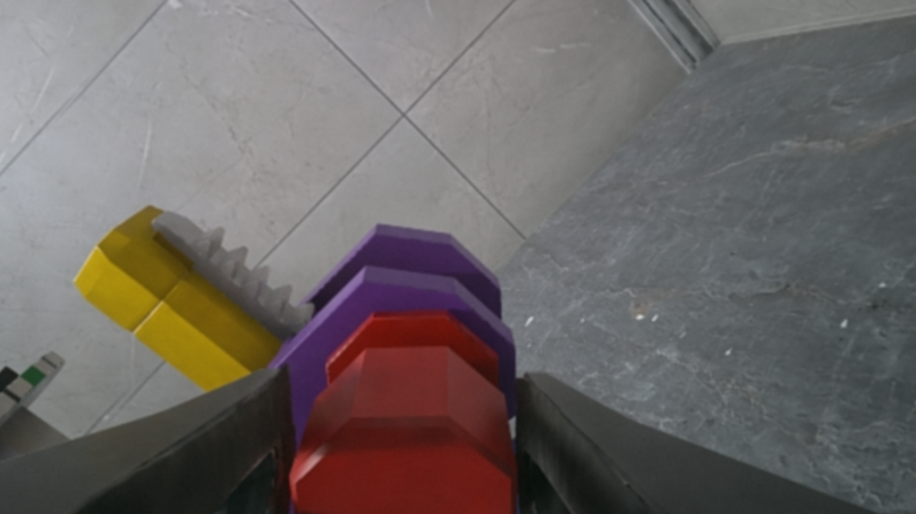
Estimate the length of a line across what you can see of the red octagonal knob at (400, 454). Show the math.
Physical size ≈ 3.1 cm
Endpoints: (295, 454), (513, 454)
Apparent size = 513 − 295 = 218 px
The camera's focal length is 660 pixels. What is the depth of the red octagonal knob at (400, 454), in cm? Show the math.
Distance = focal length × physical size ÷ apparent size = 660 × 3.1 ÷ 218 = 9.4 cm
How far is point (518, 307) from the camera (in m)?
0.585
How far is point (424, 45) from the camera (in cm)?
71.9
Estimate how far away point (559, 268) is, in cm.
57.9
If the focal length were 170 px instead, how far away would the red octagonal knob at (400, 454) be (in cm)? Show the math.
Distance = focal length × physical size ÷ apparent size = 170 × 3.1 ÷ 218 = 2.4 cm
